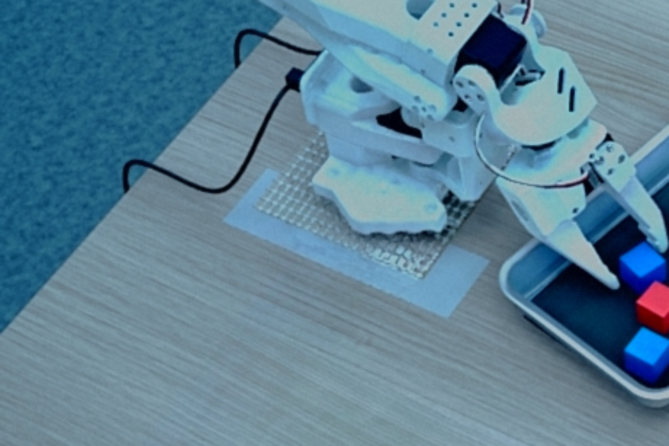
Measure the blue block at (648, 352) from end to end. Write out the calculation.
True size ~ 2.6 cm
Edge pixels: (637, 374), (658, 335)
Apparent size = sqrt((658 - 637)**2 + (374 - 335)**2) = 44 px
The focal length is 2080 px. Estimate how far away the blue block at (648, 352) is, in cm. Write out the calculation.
Depth = focal length * true size / apparent size = 2080 * 2.6 / 44 = 122.9 cm
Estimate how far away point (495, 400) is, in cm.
121.0
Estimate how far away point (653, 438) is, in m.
1.18
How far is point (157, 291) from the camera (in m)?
1.28
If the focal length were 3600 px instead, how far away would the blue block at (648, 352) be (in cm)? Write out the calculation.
Depth = focal length * true size / apparent size = 3600 * 2.6 / 44 = 212.7 cm
